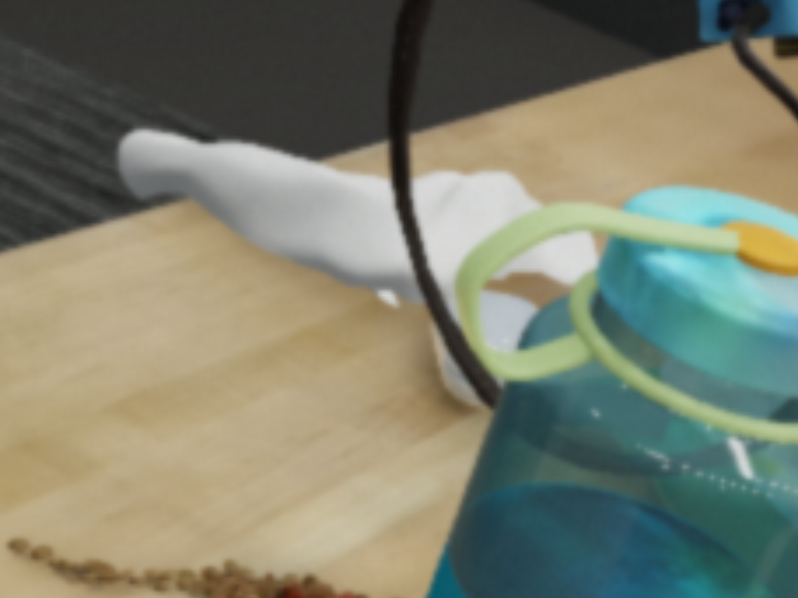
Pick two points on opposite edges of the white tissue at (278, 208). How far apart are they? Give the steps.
Physical span: about 4.1 cm
Opposite edges: (262, 248), (300, 157)
Apparent span = sqrt((300 - 262)^2 + (248 - 157)^2) = 99 px
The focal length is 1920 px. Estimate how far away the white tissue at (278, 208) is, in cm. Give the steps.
Distance = focal length * physical span / apparent span = 1920 * 4.1 / 99 = 79.5 cm
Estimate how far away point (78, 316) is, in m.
0.731
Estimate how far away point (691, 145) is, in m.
1.105
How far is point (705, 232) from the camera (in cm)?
43.0
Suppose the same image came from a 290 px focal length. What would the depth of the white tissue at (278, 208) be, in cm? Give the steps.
Distance = focal length * physical span / apparent span = 290 * 4.1 / 99 = 12.0 cm
